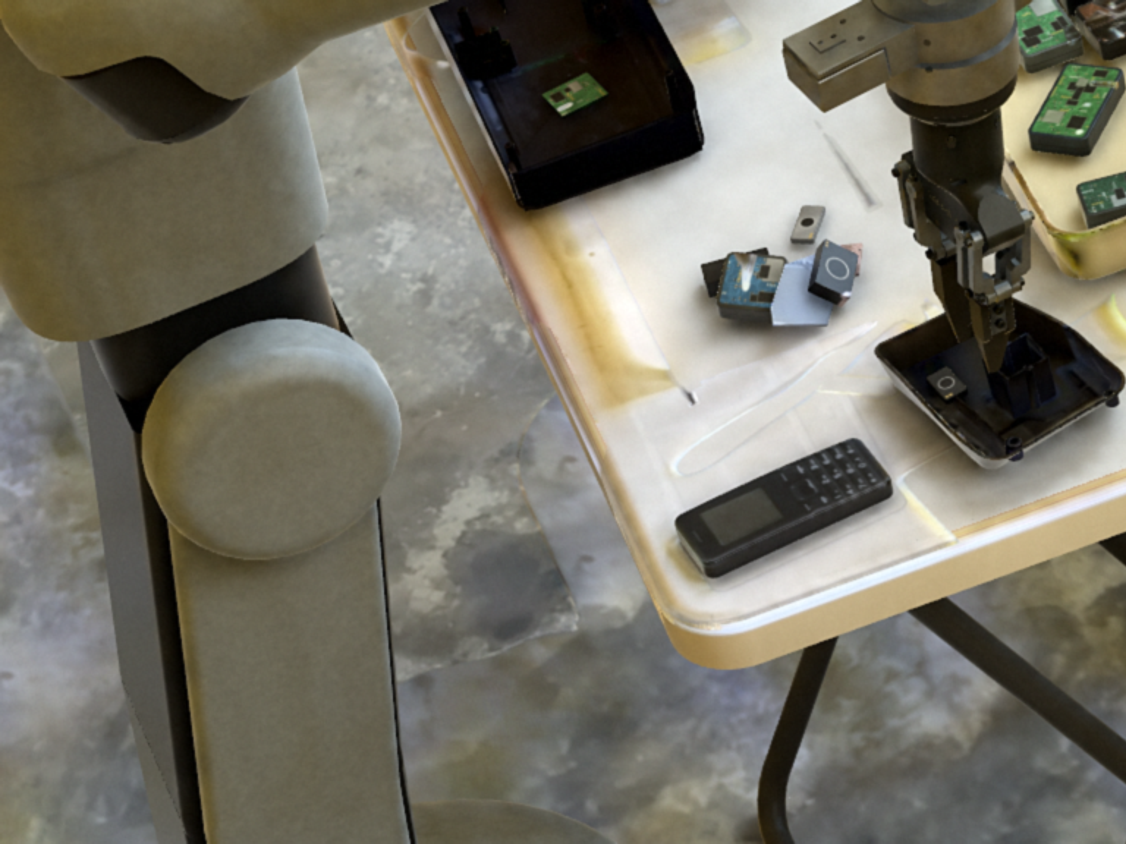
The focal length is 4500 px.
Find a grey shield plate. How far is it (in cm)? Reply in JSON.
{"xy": [801, 308], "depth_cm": 268.2}
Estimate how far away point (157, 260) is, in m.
2.42
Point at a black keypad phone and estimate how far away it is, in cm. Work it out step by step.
Pixel: (833, 485)
Edges: (687, 550), (877, 462)
Apparent size = sqrt((877 - 687)^2 + (550 - 462)^2) = 209 px
Physical size: about 12.1 cm
Distance from the camera = focal length * physical size / apparent size = 4500 * 12.1 / 209 = 260.5 cm
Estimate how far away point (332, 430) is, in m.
2.47
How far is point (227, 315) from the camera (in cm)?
249.7
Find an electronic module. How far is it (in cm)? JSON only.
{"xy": [1085, 100], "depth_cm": 277.0}
